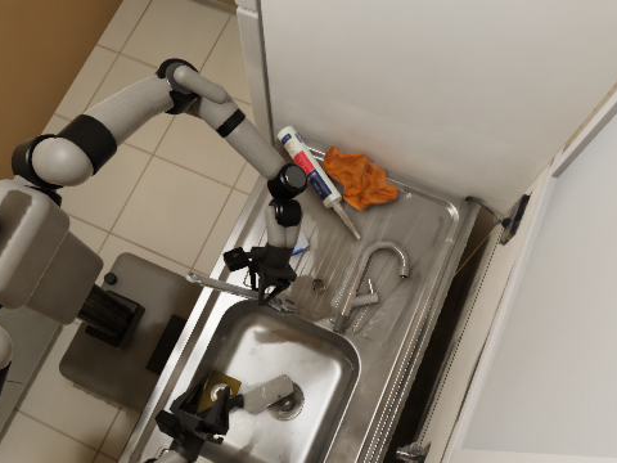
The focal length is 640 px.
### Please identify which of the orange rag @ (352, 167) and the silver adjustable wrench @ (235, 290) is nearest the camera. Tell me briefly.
The silver adjustable wrench, I think.

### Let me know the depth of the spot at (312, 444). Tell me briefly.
I'd estimate 1.49 meters.

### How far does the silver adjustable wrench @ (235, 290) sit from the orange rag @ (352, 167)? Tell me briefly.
0.46 meters or so.

